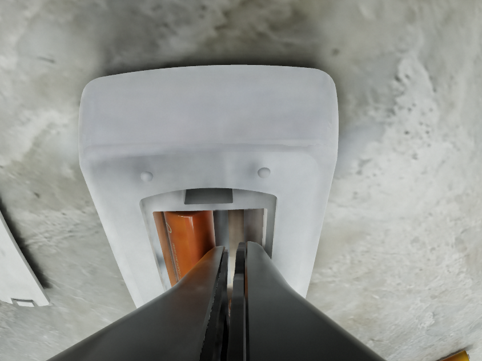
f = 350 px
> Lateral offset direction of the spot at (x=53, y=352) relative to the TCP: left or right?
Left.
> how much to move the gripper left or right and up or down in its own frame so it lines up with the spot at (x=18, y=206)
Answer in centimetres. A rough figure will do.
6 cm left, then 1 cm up.
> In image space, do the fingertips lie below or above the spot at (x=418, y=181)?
Below.
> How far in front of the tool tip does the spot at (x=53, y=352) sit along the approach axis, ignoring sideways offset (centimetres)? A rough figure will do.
~4 cm.
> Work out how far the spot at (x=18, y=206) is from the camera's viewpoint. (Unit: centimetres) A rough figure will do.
~9 cm.
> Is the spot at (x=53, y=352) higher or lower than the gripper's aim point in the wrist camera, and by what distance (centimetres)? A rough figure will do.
8 cm down.
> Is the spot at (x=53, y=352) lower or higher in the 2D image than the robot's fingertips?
Lower.
